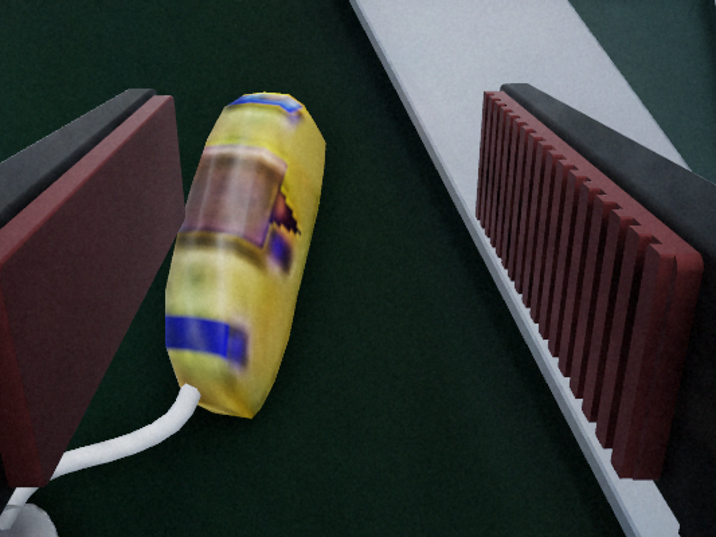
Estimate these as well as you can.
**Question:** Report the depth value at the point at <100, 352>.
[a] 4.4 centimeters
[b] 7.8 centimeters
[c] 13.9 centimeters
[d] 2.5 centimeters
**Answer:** b

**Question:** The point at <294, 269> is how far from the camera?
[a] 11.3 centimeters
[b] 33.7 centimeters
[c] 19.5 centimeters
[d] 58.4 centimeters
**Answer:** c

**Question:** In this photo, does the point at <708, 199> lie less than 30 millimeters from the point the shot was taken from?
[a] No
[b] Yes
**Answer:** a

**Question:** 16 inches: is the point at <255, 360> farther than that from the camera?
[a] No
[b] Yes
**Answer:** a

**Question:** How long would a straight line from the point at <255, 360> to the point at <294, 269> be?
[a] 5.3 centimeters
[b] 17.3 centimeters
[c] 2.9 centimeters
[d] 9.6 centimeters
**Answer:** c

